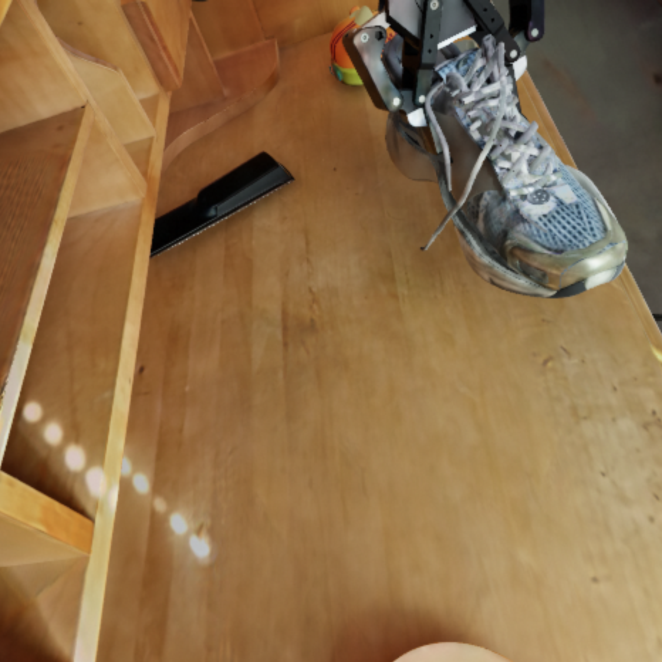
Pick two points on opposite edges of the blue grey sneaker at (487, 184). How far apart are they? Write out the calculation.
Physical size ≈ 16.9 cm
Opposite edges: (428, 93), (560, 298)
Size in the image = √((560 - 428)² + (298 - 93)²) = 244 px
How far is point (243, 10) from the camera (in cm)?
78.7
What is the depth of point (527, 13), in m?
0.396
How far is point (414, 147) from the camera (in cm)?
47.1
